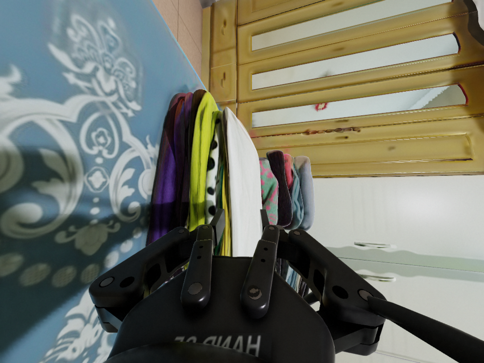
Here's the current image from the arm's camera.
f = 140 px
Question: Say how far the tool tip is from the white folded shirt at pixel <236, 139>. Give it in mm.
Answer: 143 millimeters

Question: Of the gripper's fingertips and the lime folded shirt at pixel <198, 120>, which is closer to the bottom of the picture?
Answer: the gripper's fingertips

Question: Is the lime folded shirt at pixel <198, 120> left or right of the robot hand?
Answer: left

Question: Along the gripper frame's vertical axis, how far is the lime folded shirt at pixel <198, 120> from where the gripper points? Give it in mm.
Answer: up 118 millimeters

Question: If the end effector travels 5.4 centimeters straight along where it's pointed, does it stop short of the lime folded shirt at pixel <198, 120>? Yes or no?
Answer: yes

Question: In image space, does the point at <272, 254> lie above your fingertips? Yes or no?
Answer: no

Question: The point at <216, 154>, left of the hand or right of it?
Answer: left

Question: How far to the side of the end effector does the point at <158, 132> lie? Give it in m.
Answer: left 0.146 meters

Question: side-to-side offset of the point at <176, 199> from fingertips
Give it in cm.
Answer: left 10.5 centimeters

